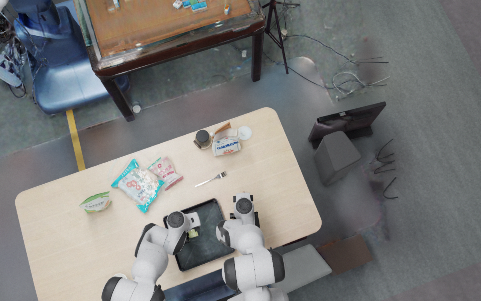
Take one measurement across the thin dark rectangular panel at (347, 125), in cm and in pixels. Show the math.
Physical size ≈ 44.4 cm
Edges: (309, 135), (375, 118)
Size in pixels = sqrt((375 - 309)^2 + (135 - 118)^2) = 68 px
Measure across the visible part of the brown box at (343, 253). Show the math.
Physical size ≈ 17.6 cm
Edges: (338, 240), (350, 269)
Size in pixels = sqrt((350 - 338)^2 + (269 - 240)^2) = 31 px
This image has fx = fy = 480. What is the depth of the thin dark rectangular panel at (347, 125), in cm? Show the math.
Distance = focal length * physical size / size in pixels = 480 * 44.4 / 68 = 313.4 cm
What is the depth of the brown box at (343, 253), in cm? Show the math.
Distance = focal length * physical size / size in pixels = 480 * 17.6 / 31 = 272.5 cm
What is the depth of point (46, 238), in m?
2.32
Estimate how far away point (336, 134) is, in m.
2.84
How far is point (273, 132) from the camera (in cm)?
247.8
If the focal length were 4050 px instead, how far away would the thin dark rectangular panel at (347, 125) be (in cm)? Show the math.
Distance = focal length * physical size / size in pixels = 4050 * 44.4 / 68 = 2644.4 cm
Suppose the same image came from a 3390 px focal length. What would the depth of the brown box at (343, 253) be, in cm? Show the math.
Distance = focal length * physical size / size in pixels = 3390 * 17.6 / 31 = 1924.6 cm
